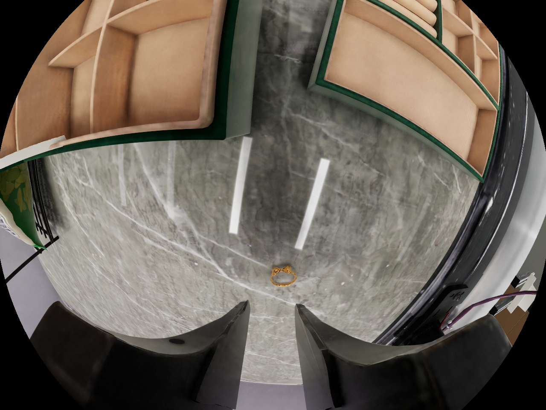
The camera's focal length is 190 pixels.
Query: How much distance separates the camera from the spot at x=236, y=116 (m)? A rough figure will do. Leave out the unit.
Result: 0.06
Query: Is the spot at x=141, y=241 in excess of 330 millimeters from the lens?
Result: Nope.
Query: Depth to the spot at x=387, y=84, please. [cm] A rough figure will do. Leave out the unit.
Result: 9
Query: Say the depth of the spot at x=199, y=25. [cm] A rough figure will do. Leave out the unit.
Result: 7
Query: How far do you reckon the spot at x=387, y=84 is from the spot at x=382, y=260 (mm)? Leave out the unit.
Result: 136
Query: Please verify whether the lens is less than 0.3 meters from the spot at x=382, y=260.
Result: Yep.
